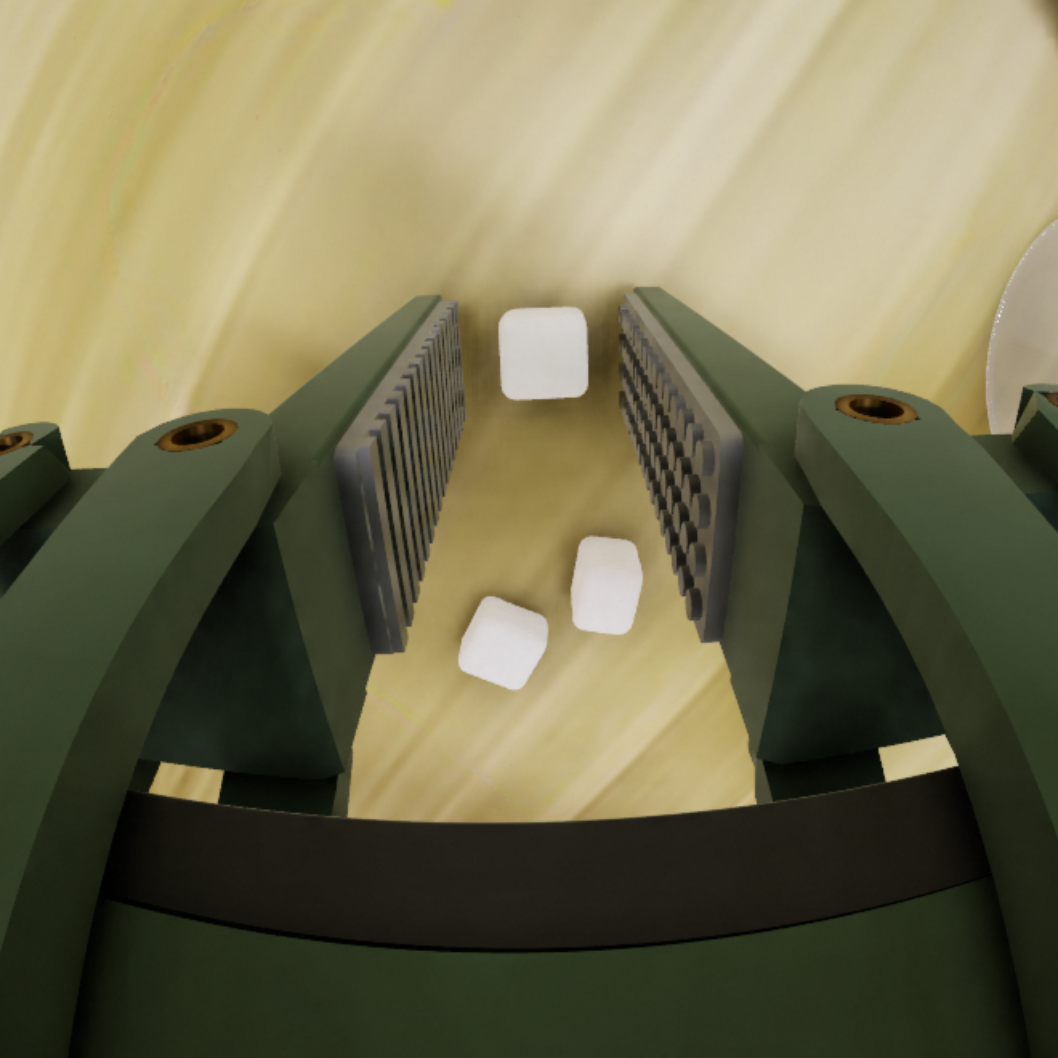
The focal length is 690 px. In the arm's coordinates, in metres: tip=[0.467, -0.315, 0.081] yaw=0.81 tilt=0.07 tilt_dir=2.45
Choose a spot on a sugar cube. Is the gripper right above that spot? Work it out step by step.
Sugar cube: at (558, 355)
Going straight down, the gripper lands at: (540, 353)
Error right in the picture ≈ 0.004 m
Error up in the picture ≈ 0.000 m
Picture right, in the arm's axes = (cos(yaw), sin(yaw)) = (cos(0.81), sin(0.81)) = (0.689, 0.724)
Picture up, in the arm's axes = (-sin(yaw), cos(yaw)) = (-0.724, 0.689)
Move = error right × picture right + error up × picture up = 0.004 × (0.689, 0.724) + 0.000 × (-0.724, 0.689) = (0.003, 0.003) m
New position = tip + move = (0.467, -0.315) + (0.003, 0.003) = (0.470, -0.312) m
Length of the move = √(0.003² + 0.003²) = 0.004 m
Lined up (within 0.02 m)? 0.004 < 0.02, so yes
